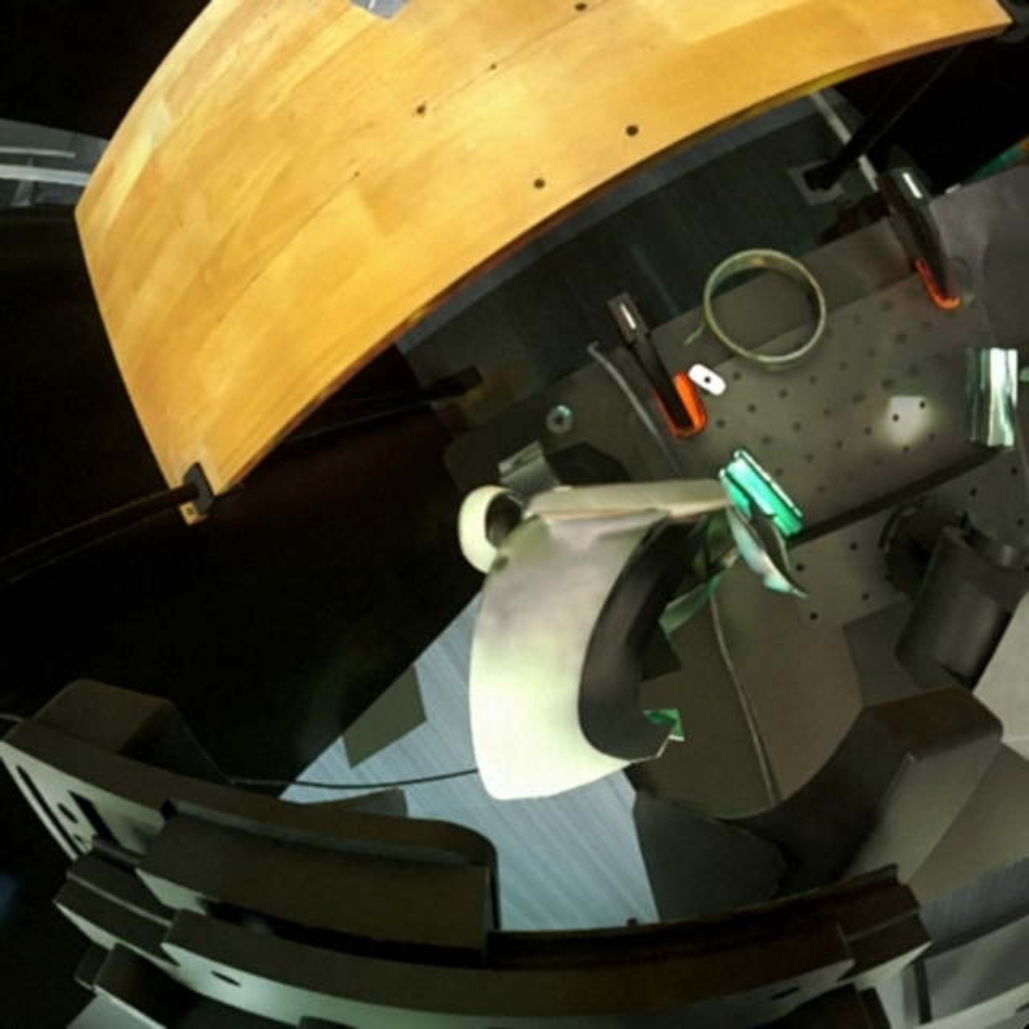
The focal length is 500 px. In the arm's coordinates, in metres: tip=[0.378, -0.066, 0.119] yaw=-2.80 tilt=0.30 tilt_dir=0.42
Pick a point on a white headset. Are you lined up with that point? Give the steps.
White headset: at (582, 626)
Going straight down, the gripper lands at: (565, 690)
Gap right in the picture ≈ 0.003 m
Gap up in the picture ≈ 0.027 m
Picture right, in the arm's axes = (cos(yaw), sin(yaw)) = (cos(-2.80), sin(-2.80)) = (-0.942, -0.335)
Picture up, in the arm's axes = (-sin(yaw), cos(yaw)) = (0.335, -0.942)
Move = gap right · picture right + gap up · picture up = 0.003 · (-0.942, -0.335) + 0.027 · (0.335, -0.942) = (0.006, -0.026) m
Target = tip + move = (0.378, -0.066) + (0.006, -0.026) = (0.384, -0.092) m
Distance to move = √(0.006² + (-0.026)²) = 0.027 m
Lined up (within 0.02 m)? 0.027 ≥ 0.02, so no
